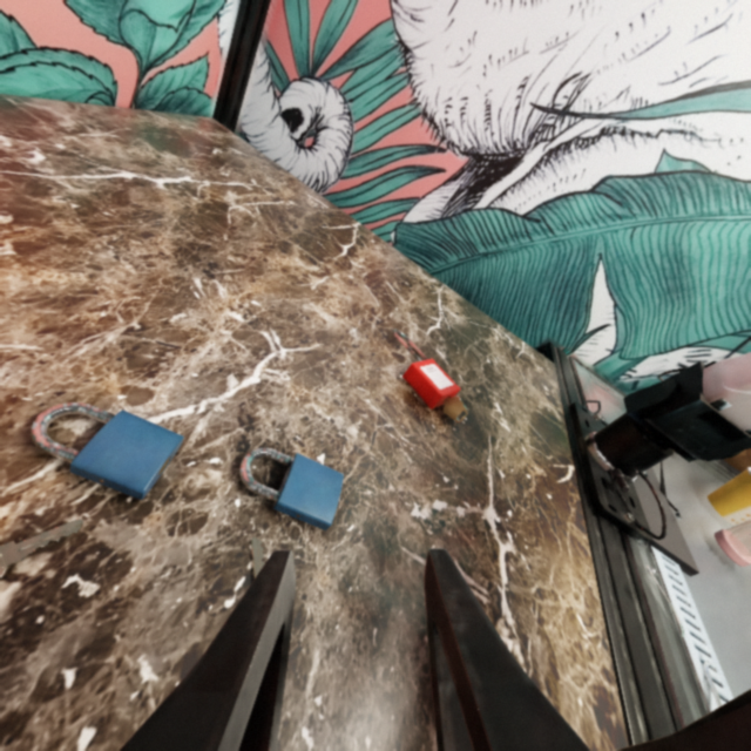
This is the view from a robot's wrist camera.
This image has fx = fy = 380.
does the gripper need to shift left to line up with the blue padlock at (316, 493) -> Yes
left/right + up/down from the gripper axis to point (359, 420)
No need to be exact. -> Left 1 cm, down 9 cm
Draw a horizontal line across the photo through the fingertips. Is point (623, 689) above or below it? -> Below
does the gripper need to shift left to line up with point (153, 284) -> Yes
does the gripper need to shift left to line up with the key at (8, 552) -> Yes
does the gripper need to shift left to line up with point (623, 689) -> No
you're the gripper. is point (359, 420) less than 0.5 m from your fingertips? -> Yes
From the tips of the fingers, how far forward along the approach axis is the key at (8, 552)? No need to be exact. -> 4 cm
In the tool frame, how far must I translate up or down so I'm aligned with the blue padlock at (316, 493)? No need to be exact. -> Down 8 cm
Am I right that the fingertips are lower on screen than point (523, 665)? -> No
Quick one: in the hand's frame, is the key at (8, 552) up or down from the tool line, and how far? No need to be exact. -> Down 4 cm
